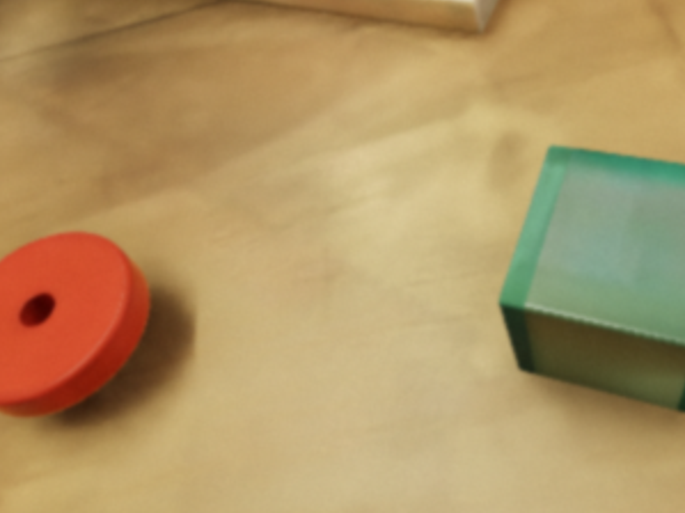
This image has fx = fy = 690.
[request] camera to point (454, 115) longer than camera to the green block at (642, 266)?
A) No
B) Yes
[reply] B)
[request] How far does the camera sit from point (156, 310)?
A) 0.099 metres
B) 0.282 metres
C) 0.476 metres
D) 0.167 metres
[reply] D)
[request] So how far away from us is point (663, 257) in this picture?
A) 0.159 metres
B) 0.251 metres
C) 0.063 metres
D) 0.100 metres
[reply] D)
